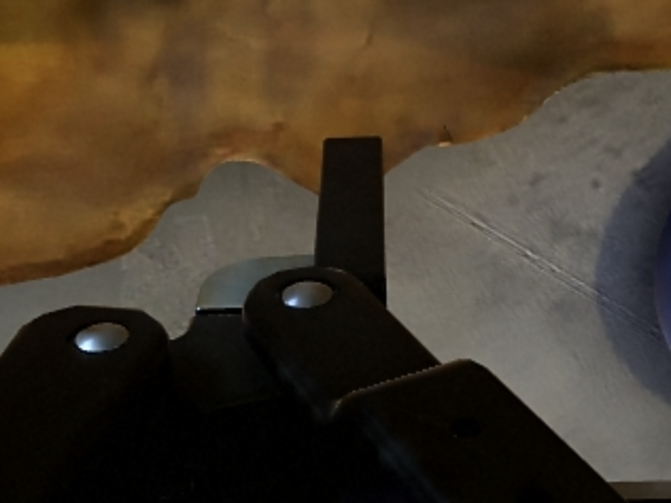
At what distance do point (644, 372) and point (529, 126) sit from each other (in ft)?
0.23

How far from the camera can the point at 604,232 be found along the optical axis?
0.922 feet

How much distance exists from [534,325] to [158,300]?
3.31 inches

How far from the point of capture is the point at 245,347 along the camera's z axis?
0.12m

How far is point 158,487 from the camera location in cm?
11.9

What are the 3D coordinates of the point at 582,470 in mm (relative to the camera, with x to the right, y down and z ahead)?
(17, 15, 90)

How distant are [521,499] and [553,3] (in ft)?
0.44

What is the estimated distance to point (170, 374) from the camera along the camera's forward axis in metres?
0.12

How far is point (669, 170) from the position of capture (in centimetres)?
27.2

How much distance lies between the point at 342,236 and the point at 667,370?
184mm

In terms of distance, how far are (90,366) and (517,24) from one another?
118mm

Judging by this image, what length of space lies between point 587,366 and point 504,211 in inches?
1.86

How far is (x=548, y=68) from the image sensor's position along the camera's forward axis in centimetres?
21.0

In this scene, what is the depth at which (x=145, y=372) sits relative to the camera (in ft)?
0.37

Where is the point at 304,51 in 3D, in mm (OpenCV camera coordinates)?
(-5, -33, 220)

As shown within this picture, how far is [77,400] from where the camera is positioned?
0.352 feet

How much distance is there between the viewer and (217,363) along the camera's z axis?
4.77 inches

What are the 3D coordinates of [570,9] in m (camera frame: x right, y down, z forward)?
(0.037, -0.038, 0.207)
